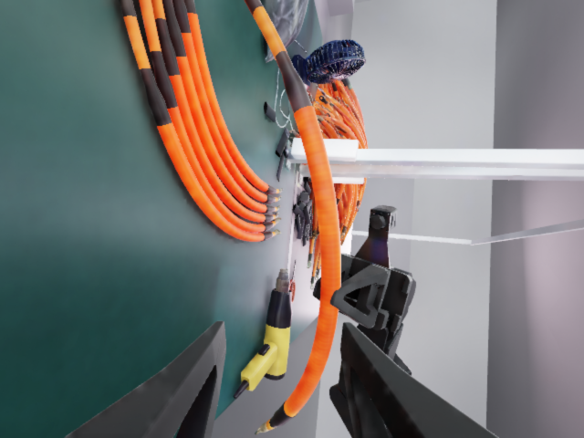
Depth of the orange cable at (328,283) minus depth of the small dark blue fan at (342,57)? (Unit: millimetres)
Just about -428 millimetres.
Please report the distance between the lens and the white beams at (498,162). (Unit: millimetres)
637 millimetres from the camera.
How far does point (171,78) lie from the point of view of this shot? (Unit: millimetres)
321 millimetres.
